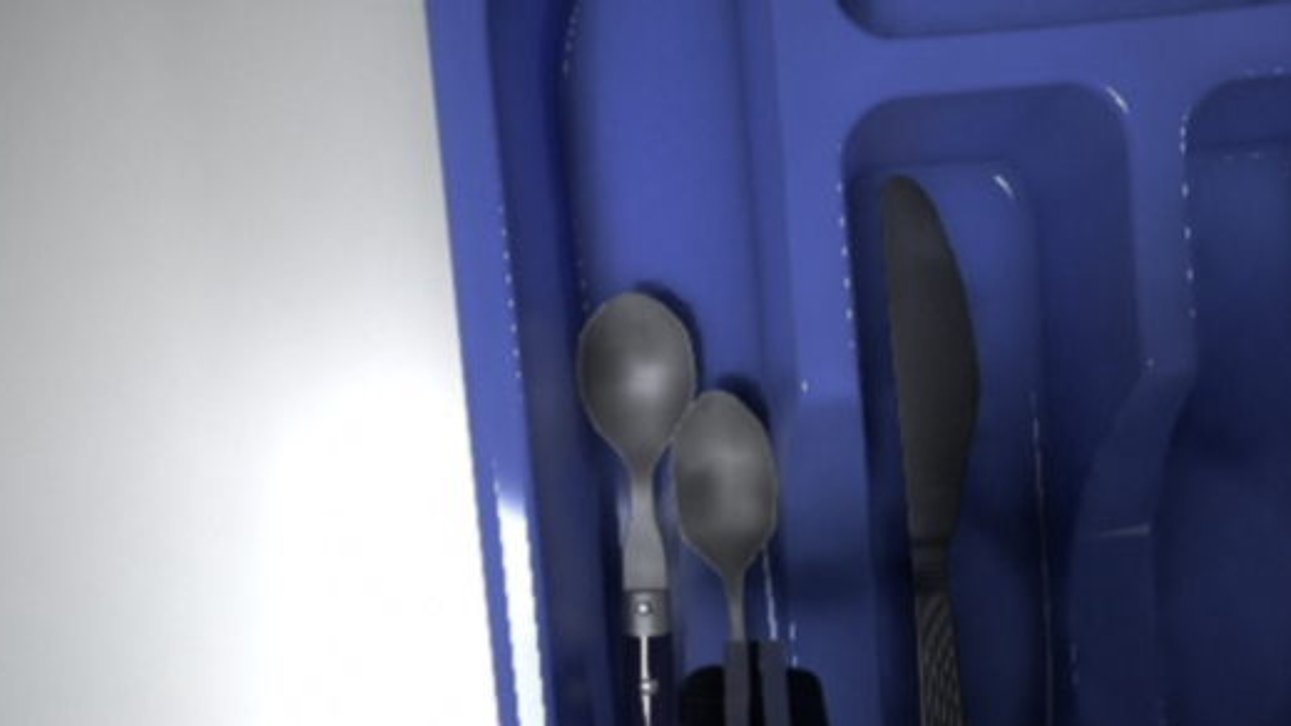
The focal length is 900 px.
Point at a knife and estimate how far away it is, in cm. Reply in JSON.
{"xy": [951, 384], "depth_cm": 21.7}
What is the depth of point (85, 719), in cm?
22.8
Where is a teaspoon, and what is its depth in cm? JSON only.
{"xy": [615, 349], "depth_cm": 21.5}
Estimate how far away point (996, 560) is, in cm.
22.3
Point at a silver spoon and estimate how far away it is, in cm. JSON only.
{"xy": [705, 491], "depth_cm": 21.9}
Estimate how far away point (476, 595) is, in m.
0.23
